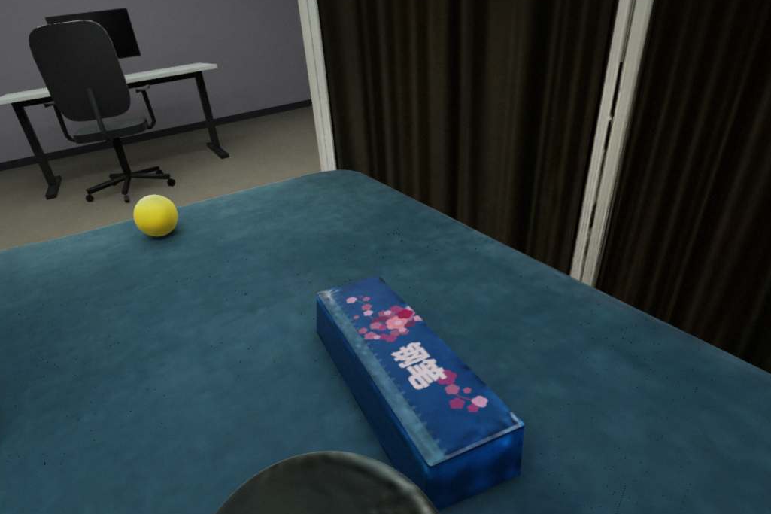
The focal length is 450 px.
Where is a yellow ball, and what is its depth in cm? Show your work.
Pixel: (155, 214)
Edge pixels: (140, 200), (171, 230)
Size in the image = sqrt((171 - 140)**2 + (230 - 200)**2) = 43 px
Physical size ~ 4.9 cm
Depth = focal length * physical size / size in the image = 450 * 4.9 / 43 = 51.3 cm
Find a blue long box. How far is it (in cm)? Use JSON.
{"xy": [419, 382], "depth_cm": 23.2}
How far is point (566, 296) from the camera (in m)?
0.341
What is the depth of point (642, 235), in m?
0.820
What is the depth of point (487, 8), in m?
0.743
